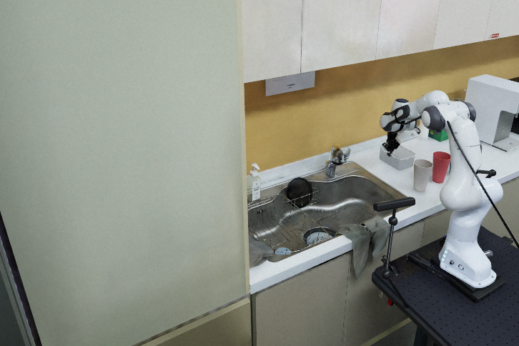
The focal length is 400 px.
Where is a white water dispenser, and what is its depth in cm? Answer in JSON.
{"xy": [492, 121], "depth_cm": 250.8}
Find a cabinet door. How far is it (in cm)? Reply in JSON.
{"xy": [304, 344], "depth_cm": 183.9}
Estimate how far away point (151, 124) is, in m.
1.115
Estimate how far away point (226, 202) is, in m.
1.337
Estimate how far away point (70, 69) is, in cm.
96.7
